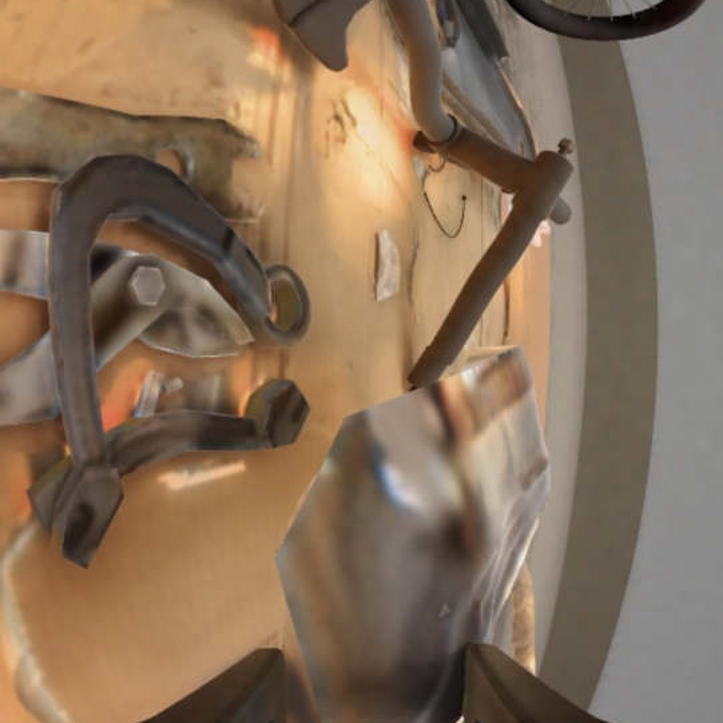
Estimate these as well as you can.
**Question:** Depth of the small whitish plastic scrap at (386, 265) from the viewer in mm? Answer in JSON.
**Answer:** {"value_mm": 300}

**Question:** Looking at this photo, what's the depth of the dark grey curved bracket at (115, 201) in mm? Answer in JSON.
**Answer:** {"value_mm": 118}

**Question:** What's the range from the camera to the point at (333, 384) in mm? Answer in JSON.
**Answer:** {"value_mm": 263}

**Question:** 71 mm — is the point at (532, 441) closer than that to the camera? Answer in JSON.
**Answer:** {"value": false}

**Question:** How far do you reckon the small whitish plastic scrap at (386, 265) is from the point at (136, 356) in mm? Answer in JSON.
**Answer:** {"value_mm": 194}

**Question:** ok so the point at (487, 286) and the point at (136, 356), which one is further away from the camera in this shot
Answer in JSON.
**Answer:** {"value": "point at (487, 286)"}

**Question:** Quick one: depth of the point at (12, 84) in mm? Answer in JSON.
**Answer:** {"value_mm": 90}

